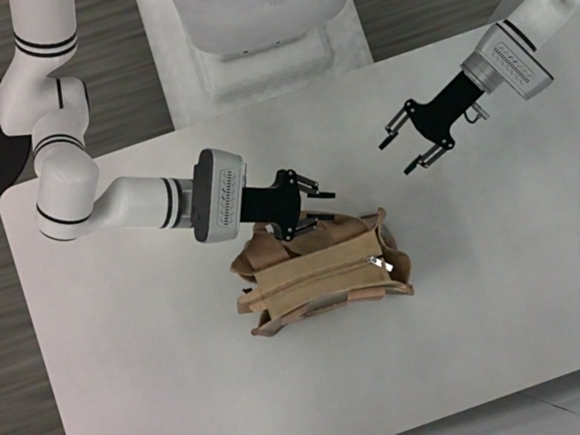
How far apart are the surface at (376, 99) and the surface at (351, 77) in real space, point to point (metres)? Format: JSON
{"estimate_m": 0.06}
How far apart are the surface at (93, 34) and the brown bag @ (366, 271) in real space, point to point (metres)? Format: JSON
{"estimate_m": 1.35}
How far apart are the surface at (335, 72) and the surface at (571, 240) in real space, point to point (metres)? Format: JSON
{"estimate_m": 0.71}
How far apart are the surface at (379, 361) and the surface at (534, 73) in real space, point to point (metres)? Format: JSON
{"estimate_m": 0.55}
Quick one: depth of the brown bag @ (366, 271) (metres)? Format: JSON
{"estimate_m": 1.04}
